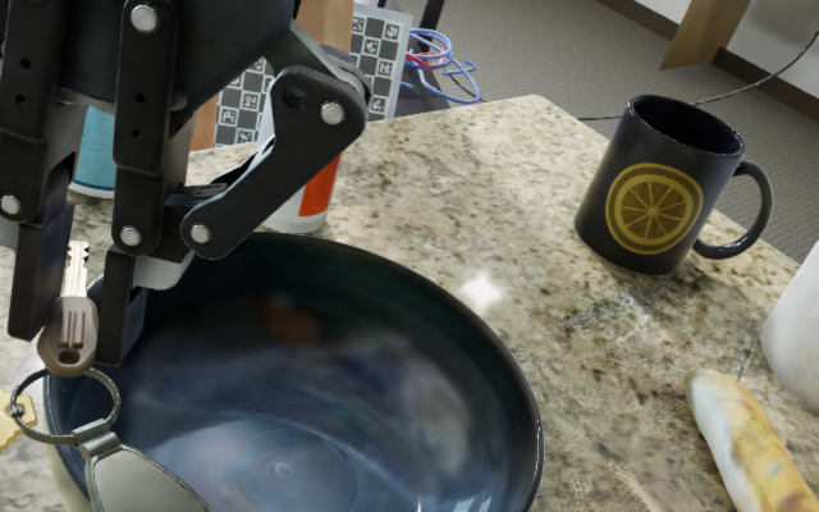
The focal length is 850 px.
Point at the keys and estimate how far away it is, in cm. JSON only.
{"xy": [136, 488], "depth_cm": 21.1}
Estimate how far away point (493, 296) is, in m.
0.52
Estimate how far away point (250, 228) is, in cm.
21.6
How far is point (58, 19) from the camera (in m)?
0.19
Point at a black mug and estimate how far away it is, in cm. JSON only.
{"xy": [667, 152], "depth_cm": 54.1}
